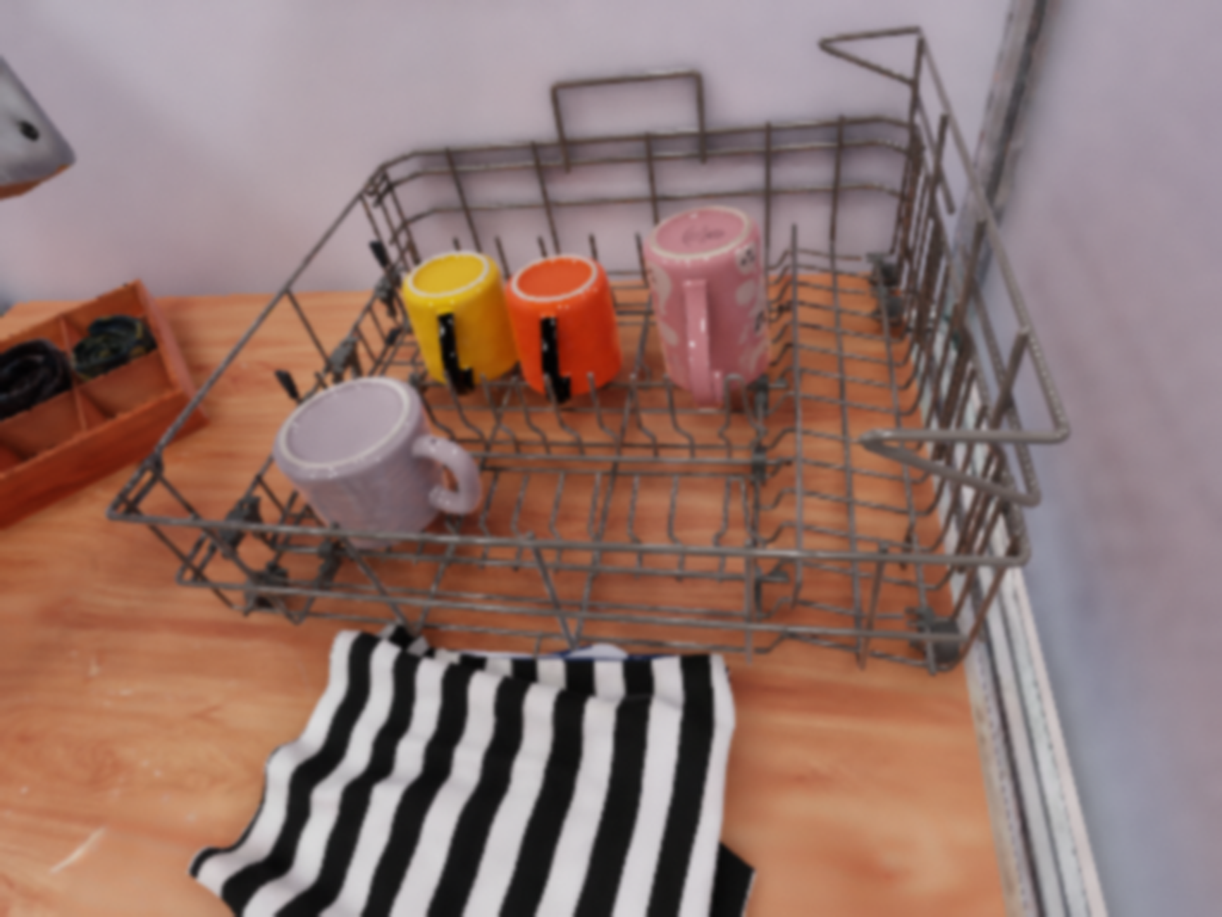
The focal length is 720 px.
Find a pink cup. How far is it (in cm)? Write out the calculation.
Pixel: (731, 316)
Edges: (656, 318), (766, 296)
Span in pixels = √((766 − 656)² + (318 − 296)²) = 112 px
Physical span ≈ 8.3 cm
Depth = focal length × physical span ÷ span in pixels = 720 × 8.3 ÷ 112 = 53.4 cm
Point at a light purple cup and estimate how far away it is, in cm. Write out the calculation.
Pixel: (392, 481)
Edges: (315, 394), (427, 524)
Span in pixels = √((427 − 315)² + (524 − 394)²) = 172 px
Physical span ≈ 12.2 cm
Depth = focal length × physical span ÷ span in pixels = 720 × 12.2 ÷ 172 = 51.1 cm
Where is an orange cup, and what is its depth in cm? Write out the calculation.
Pixel: (585, 335)
Edges: (549, 256), (580, 393)
Span in pixels = √((580 − 549)² + (393 − 256)²) = 140 px
Physical span ≈ 11.6 cm
Depth = focal length × physical span ÷ span in pixels = 720 × 11.6 ÷ 140 = 59.7 cm
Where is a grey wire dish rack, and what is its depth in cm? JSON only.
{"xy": [927, 638], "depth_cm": 36.3}
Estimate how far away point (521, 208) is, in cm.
74.1
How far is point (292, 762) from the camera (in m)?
0.44
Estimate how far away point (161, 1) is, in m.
0.64
